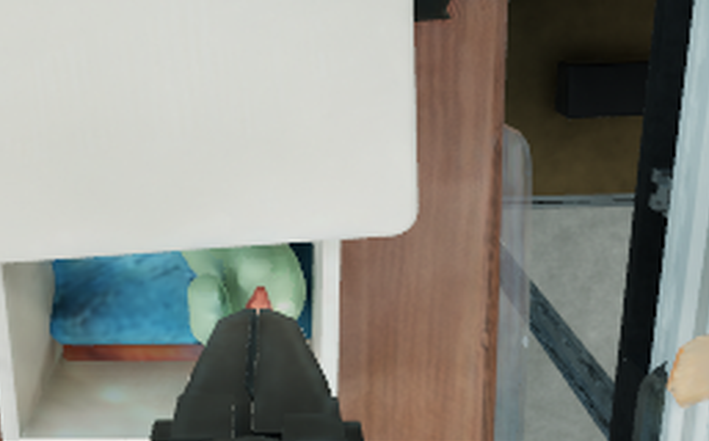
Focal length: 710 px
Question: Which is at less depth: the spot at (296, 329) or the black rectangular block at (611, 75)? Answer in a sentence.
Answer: The spot at (296, 329) and the black rectangular block at (611, 75) differ in depth, and the closer of them is the spot at (296, 329).

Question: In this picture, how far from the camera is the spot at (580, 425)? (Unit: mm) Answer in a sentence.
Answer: The z-distance from the camera to the spot at (580, 425) is 1199 millimetres.

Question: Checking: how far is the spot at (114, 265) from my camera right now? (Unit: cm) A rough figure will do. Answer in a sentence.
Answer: The distance between the lens and the spot at (114, 265) is 26 centimetres.

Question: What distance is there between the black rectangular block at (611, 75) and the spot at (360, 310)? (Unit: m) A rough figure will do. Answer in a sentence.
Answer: In the real scene, the black rectangular block at (611, 75) and the spot at (360, 310) are separated by 0.56 metres, point to point.

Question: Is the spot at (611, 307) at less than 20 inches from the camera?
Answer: no

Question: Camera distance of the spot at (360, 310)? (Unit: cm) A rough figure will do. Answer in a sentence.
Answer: Looking through the camera, the spot at (360, 310) is about 33 centimetres away.

